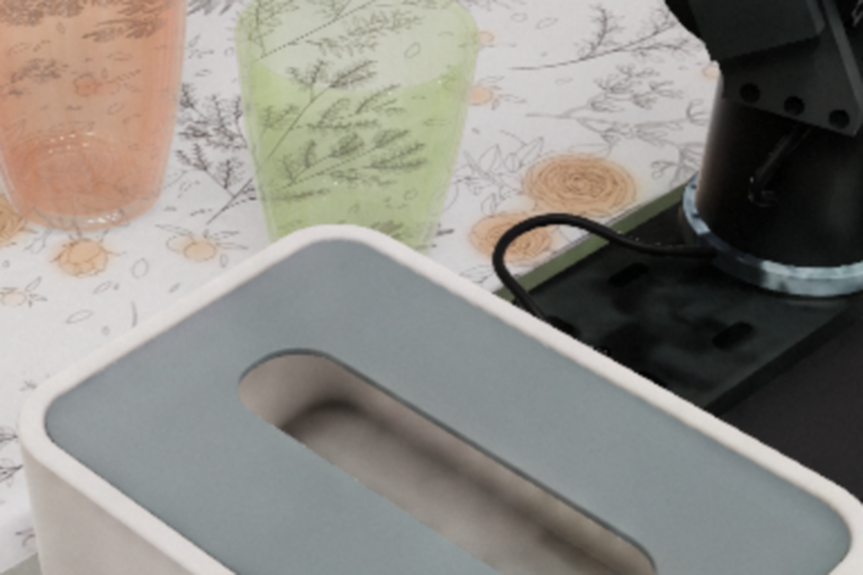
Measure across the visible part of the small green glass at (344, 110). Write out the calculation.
Actual span ≈ 6.9 cm
Edge pixels: (240, 105), (467, 118)
Apparent span = √((467 − 240)² + (118 − 105)²) = 227 px
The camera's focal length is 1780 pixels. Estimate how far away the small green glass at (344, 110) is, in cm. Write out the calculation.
Distance = focal length × actual span / apparent span = 1780 × 6.9 / 227 = 54.1 cm
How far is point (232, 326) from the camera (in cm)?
45.7
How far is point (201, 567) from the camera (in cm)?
39.4
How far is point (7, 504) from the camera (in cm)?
50.0
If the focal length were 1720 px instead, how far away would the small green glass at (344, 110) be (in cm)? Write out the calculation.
Distance = focal length × actual span / apparent span = 1720 × 6.9 / 227 = 52.3 cm
